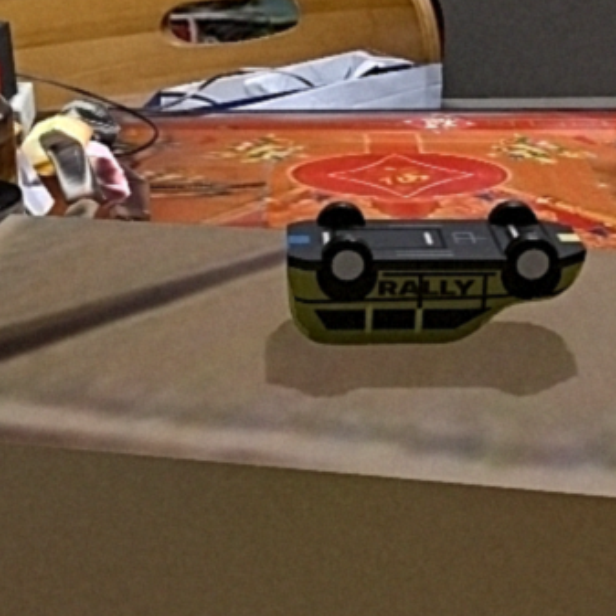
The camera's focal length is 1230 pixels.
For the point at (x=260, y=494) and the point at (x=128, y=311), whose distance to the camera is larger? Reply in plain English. Probably the point at (x=128, y=311).
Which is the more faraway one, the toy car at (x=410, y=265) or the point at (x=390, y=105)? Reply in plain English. The point at (x=390, y=105), by depth.
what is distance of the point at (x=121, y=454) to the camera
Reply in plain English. Close to 23.6 cm.
